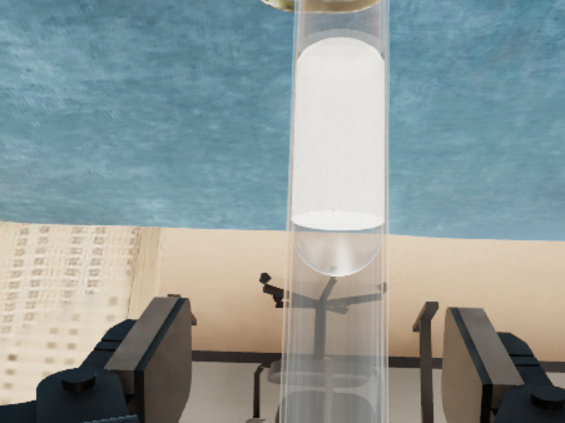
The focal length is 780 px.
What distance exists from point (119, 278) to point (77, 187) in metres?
0.176

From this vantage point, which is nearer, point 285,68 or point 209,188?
point 285,68

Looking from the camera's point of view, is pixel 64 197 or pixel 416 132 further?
pixel 64 197

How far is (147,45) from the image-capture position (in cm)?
51.0

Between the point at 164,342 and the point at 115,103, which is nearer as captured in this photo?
the point at 164,342

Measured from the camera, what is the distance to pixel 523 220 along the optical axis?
31.21 inches

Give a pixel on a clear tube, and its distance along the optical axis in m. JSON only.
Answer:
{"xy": [335, 160], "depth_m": 0.149}

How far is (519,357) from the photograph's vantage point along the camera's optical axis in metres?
0.139

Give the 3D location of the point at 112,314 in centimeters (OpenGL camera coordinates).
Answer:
(-19.2, -11.6, -88.6)

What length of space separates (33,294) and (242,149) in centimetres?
36.1

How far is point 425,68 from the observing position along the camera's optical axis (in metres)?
0.520

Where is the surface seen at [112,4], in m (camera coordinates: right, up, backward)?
(-0.103, 0.126, -0.468)

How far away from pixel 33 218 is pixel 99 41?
1.287 ft

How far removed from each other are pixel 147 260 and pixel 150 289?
34 millimetres

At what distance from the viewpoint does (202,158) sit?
0.679 metres

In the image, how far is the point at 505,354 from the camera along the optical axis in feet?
0.429

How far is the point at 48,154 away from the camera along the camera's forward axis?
0.686 m

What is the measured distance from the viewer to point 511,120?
58.6 centimetres
